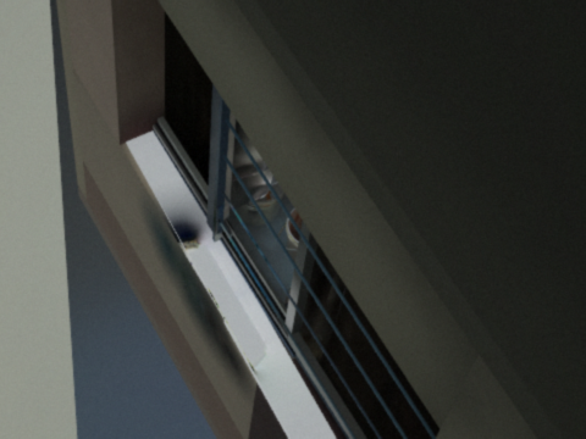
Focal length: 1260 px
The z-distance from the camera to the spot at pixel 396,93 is 9.2 ft.
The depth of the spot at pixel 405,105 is 9.2 ft.
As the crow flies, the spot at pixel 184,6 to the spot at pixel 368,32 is 2.3 ft.
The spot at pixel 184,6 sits 11.1 ft from the camera.
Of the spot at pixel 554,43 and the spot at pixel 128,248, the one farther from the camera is the spot at pixel 128,248.
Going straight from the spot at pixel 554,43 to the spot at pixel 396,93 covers 1.3 ft.
